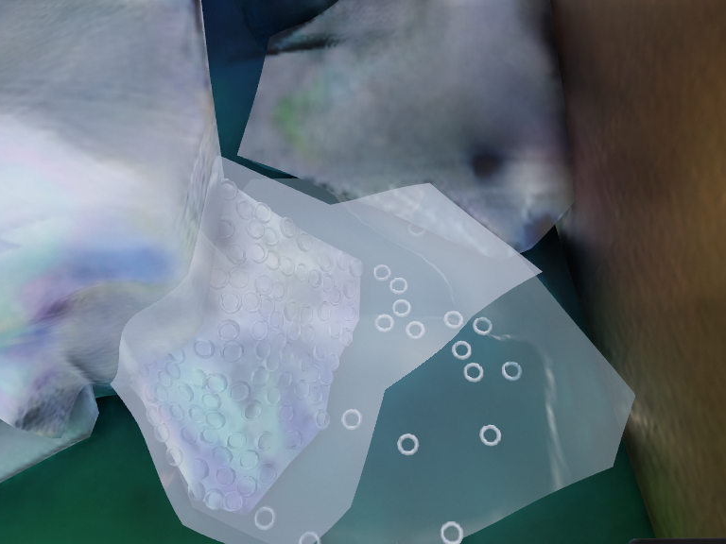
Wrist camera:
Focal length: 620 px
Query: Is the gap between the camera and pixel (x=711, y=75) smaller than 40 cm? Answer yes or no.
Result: yes
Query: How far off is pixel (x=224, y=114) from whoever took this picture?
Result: 32.3 cm
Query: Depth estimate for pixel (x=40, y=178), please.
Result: 14.3 cm
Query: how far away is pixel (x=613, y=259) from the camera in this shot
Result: 22.4 cm
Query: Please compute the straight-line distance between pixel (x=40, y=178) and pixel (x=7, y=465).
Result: 14.7 cm
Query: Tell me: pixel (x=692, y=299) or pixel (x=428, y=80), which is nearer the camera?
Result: pixel (x=692, y=299)
